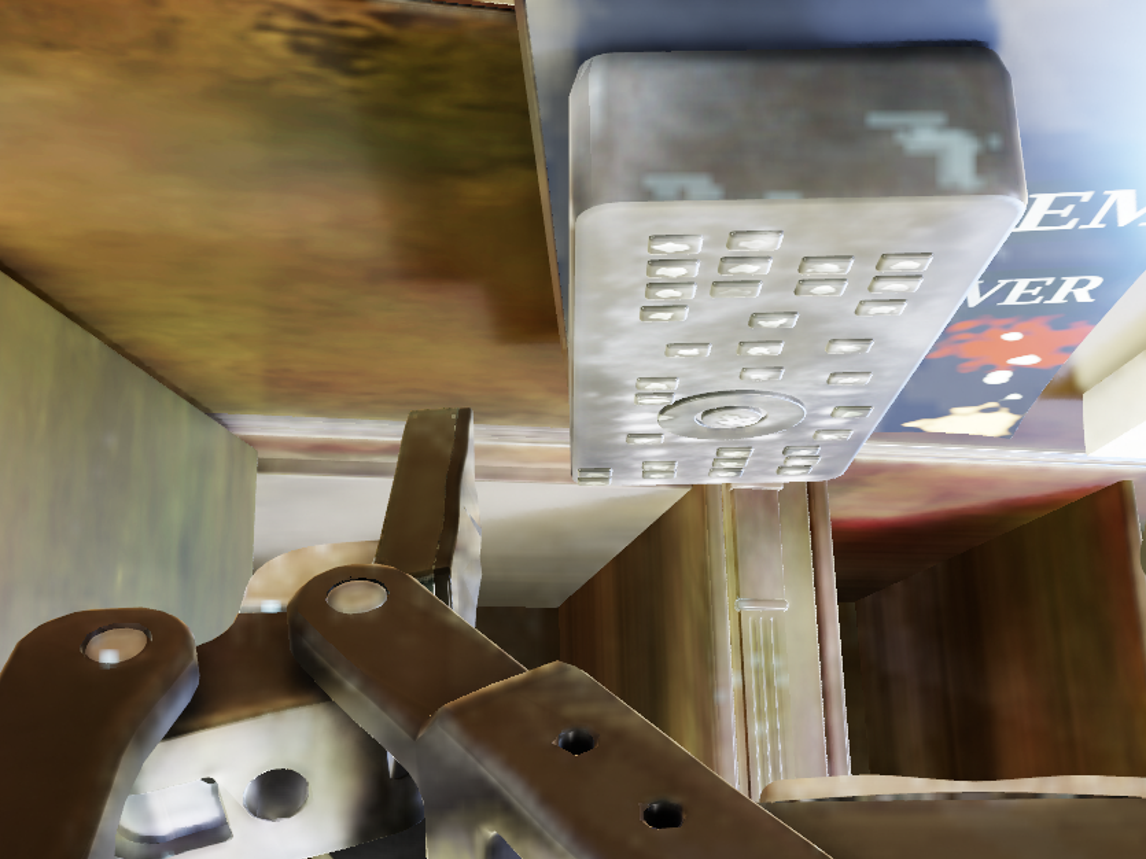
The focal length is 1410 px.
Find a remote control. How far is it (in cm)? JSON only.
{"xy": [695, 195], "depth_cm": 17.5}
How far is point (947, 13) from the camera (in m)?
0.177
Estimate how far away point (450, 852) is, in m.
0.098
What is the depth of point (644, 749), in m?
0.091
